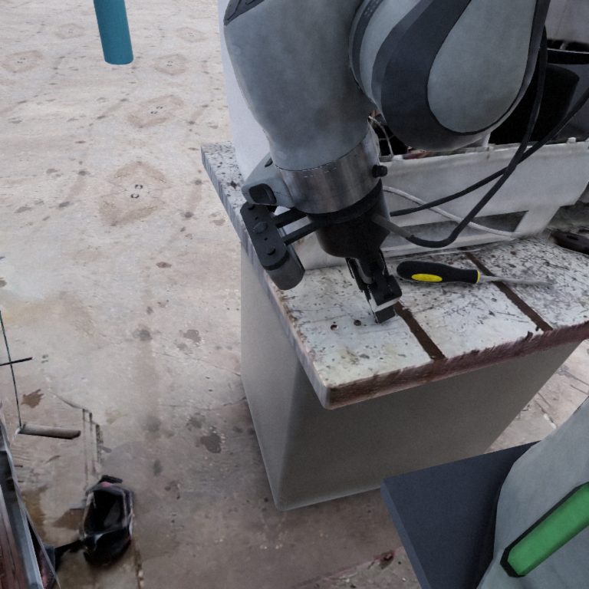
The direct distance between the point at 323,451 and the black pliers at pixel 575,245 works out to 586 mm.
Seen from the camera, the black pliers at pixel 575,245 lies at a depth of 725 mm.
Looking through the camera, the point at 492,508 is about 252 mm away.
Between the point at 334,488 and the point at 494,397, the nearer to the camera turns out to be the point at 494,397.
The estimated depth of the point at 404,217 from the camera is 649 mm.
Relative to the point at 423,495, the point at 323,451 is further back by 755 mm.
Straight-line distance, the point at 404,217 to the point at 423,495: 442 mm.
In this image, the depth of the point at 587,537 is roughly 171 mm.
